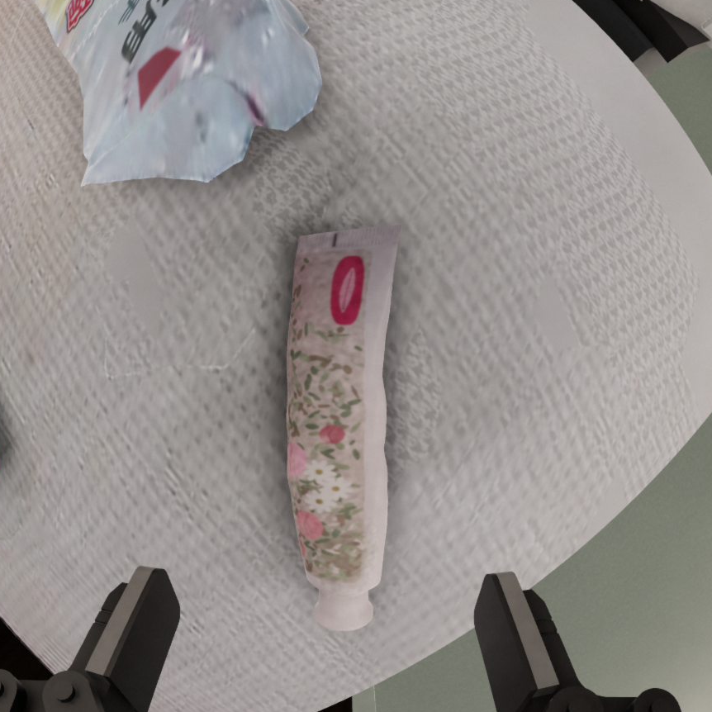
Question: What's the z-distance of the point at column 572, row 37 from the camera, in centimetres?
Answer: 18cm

Question: the camera and the white tube at column 356, row 489 more than 7.9cm apart? Reply YES or NO.
Answer: YES

Question: How far from the camera would you say the point at column 14, row 236 is, in centimetres?
Answer: 18cm

Question: Out of the point at column 440, row 685 and the point at column 495, row 214, which one is the farther away?
Answer: the point at column 440, row 685

Question: Q: distance between the point at column 572, row 37 and the point at column 465, row 323, in centimetres?
Answer: 21cm

